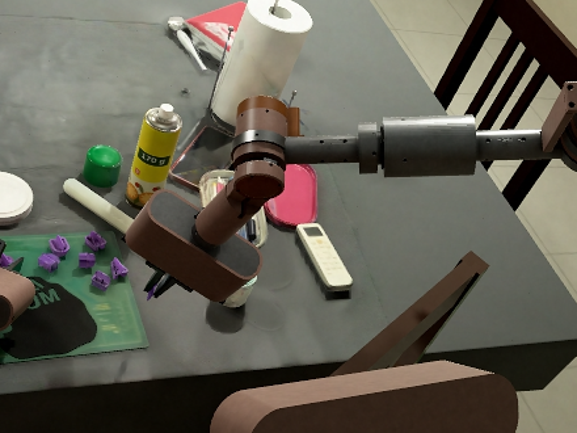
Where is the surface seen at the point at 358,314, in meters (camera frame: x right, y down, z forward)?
(0.111, 0.155, 1.342)

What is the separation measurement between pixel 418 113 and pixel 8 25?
85.9 cm

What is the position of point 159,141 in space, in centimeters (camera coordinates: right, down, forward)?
(-19.3, -11.2, 125.9)

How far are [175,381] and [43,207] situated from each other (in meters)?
0.355

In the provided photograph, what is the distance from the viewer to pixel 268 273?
1.344m

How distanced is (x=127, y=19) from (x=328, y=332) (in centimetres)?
83.9

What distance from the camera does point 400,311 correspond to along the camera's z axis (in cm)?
137.7

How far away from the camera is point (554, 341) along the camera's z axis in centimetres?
144.4

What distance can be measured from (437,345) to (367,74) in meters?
0.755

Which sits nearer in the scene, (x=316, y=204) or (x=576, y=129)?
(x=576, y=129)

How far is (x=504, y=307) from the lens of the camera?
4.803 feet

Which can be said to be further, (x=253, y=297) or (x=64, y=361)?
(x=253, y=297)

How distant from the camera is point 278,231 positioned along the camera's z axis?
1423 millimetres

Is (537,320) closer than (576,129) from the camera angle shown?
No

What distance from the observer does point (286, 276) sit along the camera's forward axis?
4.439 feet

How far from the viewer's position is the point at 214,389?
47.29 inches

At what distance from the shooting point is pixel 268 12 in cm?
146.8
